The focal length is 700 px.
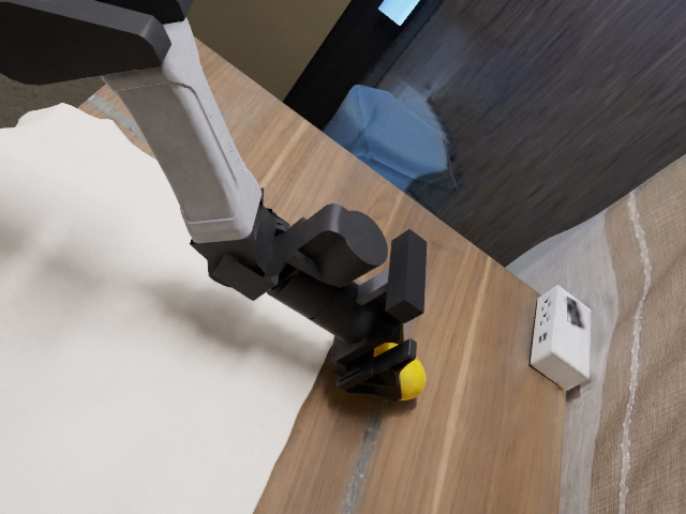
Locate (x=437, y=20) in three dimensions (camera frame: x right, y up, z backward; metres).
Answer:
(0.285, 0.709, -2.101)

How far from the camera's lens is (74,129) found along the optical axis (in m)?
0.778

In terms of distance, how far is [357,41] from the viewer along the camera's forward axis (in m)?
2.157

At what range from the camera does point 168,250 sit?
2.474 ft

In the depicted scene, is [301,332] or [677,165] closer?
[301,332]

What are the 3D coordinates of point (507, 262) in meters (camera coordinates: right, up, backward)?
(0.615, -0.022, -2.611)

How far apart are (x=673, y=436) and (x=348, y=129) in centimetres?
147.5

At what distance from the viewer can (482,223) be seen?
252.8 centimetres

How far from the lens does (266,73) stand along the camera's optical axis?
2290 mm

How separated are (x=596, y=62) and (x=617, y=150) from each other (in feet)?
1.009

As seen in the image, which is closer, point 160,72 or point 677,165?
point 160,72

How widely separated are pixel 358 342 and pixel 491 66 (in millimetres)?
1642

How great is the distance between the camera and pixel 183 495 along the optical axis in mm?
616

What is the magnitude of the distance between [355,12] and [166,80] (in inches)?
67.54

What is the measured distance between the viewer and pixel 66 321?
2.135ft

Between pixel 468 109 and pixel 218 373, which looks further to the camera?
pixel 468 109

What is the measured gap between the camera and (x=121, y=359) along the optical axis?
0.657m

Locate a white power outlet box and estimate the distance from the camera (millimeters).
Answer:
(564,356), 952 millimeters
